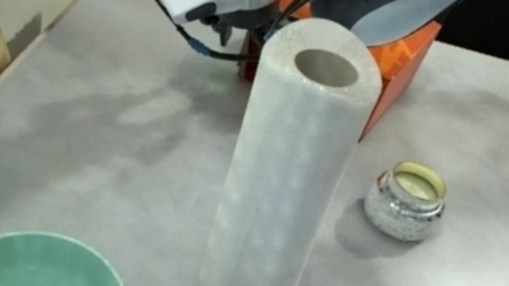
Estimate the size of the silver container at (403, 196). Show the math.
Real span ≈ 9.1 cm
Edges: (385, 234), (429, 168)
Apparent span = √((429 - 385)² + (234 - 168)²) = 79 px
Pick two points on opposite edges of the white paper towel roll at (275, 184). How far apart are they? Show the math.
Real span ≈ 7.2 cm
Edges: (230, 166), (328, 207)
Apparent span = √((328 - 230)² + (207 - 166)²) = 106 px
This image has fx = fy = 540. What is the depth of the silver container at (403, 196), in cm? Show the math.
Distance from the camera = focal length × real span / apparent span = 540 × 9.1 / 79 = 62.2 cm
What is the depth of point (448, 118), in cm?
80.1
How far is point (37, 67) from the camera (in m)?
0.713
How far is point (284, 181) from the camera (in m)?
0.338
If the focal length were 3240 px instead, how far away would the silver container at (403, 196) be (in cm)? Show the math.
Distance from the camera = focal length × real span / apparent span = 3240 × 9.1 / 79 = 373.2 cm
